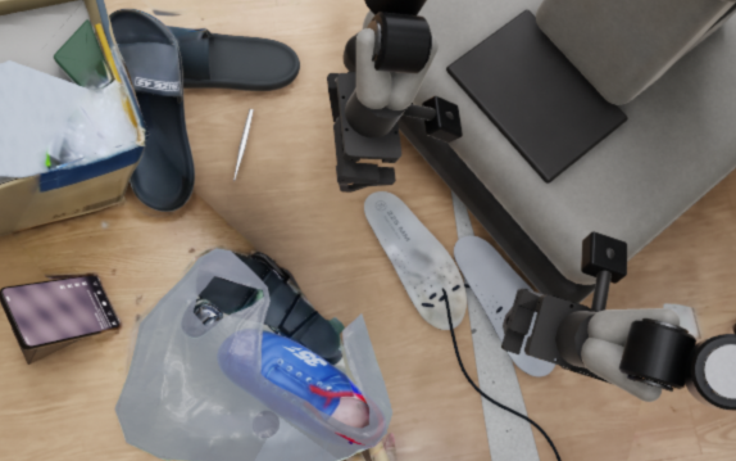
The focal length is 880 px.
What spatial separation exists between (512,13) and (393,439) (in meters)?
0.593

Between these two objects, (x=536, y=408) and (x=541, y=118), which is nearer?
(x=541, y=118)

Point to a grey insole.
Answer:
(413, 251)

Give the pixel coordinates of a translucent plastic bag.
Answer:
[271, 428]

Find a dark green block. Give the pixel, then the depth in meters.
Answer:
[87, 67], 1.097 meters

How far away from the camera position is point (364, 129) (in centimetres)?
94.6

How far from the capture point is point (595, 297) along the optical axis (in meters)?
0.898

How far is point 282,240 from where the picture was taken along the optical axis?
4.097 feet

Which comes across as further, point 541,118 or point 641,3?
point 541,118

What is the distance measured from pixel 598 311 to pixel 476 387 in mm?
369

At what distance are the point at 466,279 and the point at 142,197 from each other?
1.540ft

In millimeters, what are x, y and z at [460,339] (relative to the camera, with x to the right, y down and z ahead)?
(130, 153, 1245)

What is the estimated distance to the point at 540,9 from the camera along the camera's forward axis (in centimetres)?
114.0

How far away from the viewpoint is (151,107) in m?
1.217

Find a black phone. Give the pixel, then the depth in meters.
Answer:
(82, 303), 1.140 meters

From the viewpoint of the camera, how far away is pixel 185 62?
124.5 cm

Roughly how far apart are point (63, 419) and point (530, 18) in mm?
810

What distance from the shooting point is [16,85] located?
41.47 inches

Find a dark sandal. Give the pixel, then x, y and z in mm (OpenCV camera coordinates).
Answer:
[271, 67], at (-144, -242, 1304)

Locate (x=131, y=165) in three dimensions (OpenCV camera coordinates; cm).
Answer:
(-29.9, -8.3, 110.3)

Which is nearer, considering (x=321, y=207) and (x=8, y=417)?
(x=8, y=417)

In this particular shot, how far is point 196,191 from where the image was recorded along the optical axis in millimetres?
1251
